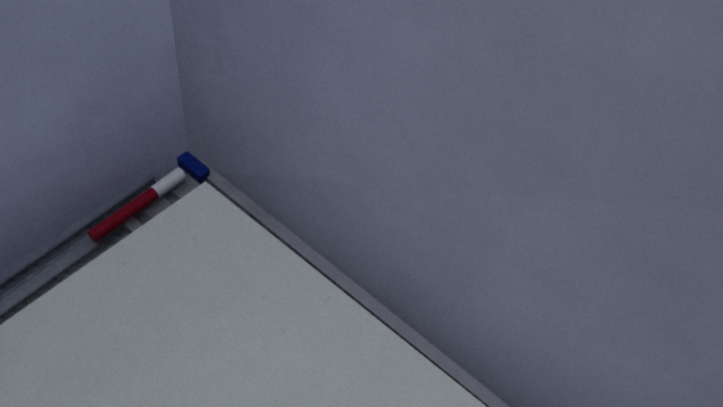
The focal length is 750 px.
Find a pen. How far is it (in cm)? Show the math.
Pixel: (157, 193)
Opposite edges: (90, 238), (183, 171)
Apparent size = sqrt((183 - 90)^2 + (238 - 171)^2) = 115 px
True size ≈ 9.2 cm
Distance from the camera = focal length * true size / apparent size = 750 * 9.2 / 115 = 60.0 cm
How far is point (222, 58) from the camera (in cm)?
54.8
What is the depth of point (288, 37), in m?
0.478
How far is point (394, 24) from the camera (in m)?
0.406
